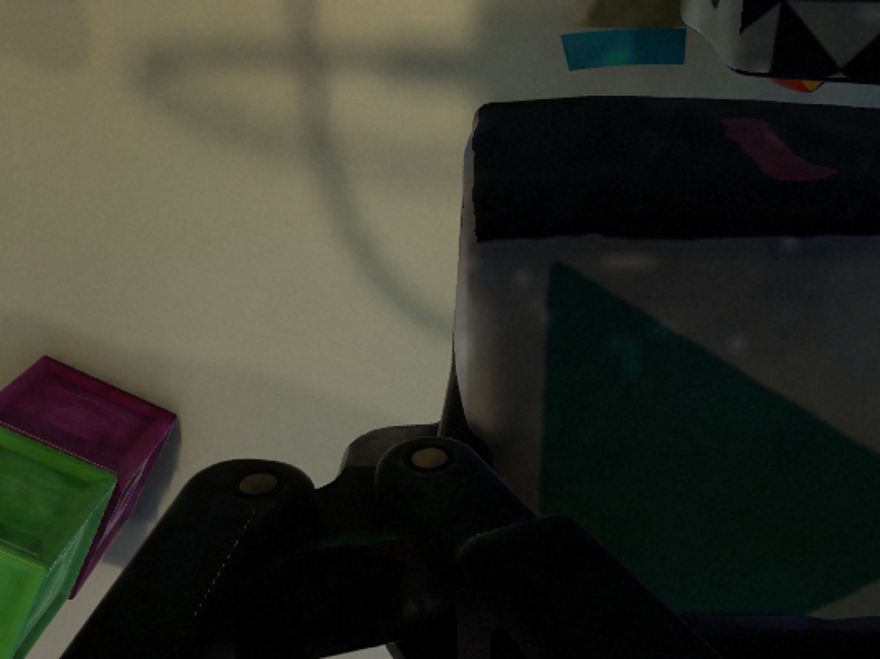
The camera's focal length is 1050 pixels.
Along the viewing direction, how far away is the purple cube at column 38, row 412?
36cm
lateral delta fingertips to the purple cube at column 38, row 412
left by 20cm
What's the tool-frame vertical offset between the gripper's line and the purple cube at column 38, row 412?
down by 9cm
